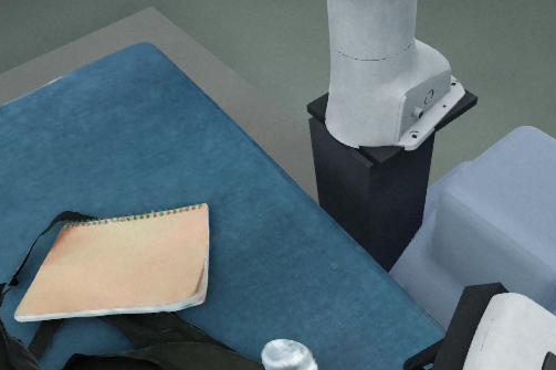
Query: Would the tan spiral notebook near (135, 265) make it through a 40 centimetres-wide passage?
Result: yes
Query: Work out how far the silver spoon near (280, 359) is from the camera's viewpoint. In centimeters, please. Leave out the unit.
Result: 45.1
